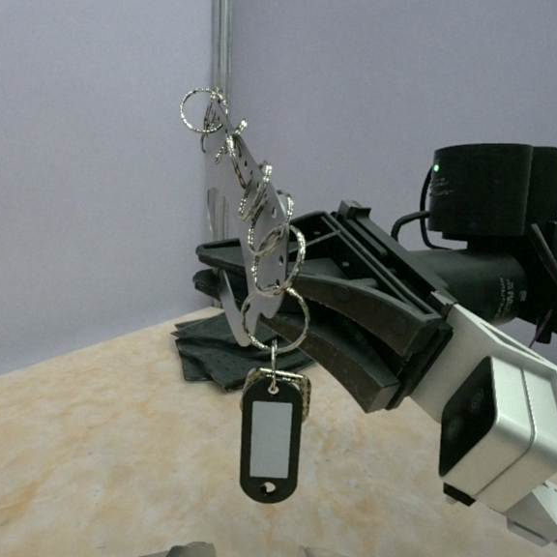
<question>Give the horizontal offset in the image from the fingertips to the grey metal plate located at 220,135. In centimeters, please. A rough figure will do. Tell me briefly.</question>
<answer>Something like 2 cm left.</answer>
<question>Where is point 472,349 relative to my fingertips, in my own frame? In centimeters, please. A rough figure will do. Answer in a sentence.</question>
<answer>Move the gripper 9 cm right, 0 cm up and 9 cm forward.</answer>
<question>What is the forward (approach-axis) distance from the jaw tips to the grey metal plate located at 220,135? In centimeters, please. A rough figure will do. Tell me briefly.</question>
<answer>Something like 14 cm.</answer>
